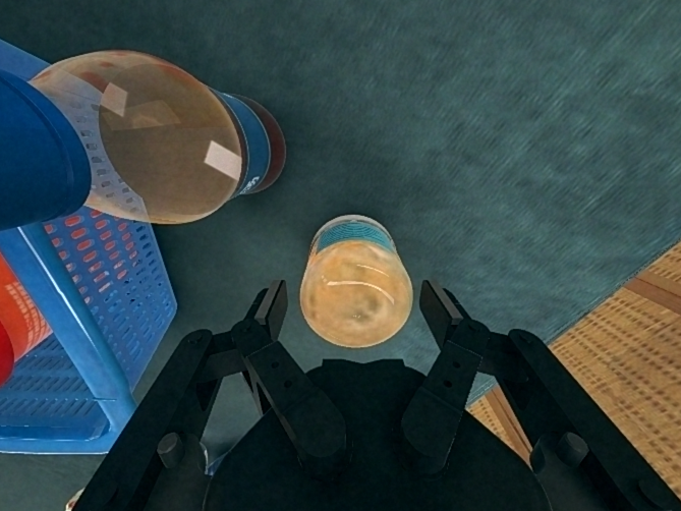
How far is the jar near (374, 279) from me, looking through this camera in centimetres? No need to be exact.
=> Maybe 12 centimetres.
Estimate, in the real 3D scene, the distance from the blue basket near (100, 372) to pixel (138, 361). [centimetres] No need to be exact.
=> I get 5 centimetres.
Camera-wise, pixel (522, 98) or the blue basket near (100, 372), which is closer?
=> Going with the blue basket near (100, 372).
